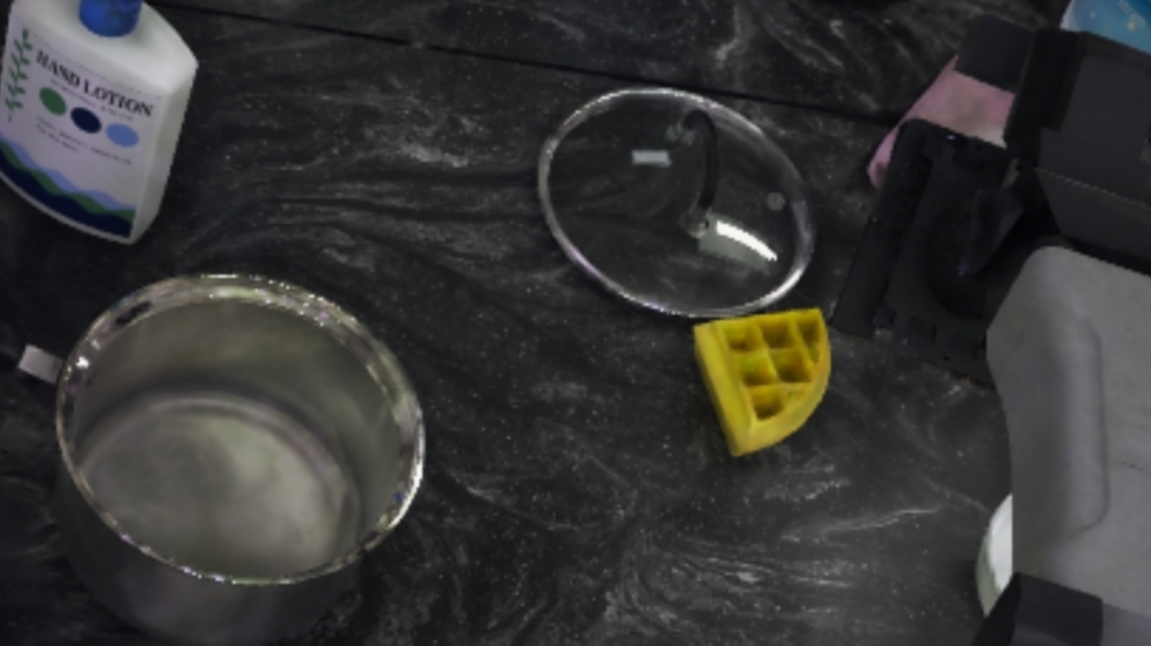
Query: Jaw opening for the yellow wedge located at column 755, row 383?
Result: 7 cm.
Query: Please work out how wide the clear glass lid located at column 644, row 177 is.
Result: 17 cm.
Query: Distance of the clear glass lid located at column 644, row 177 from the lens?
Result: 155 cm.
Query: Depth of the silver metal pot located at column 228, row 420 from the viewer?
Result: 140 cm.
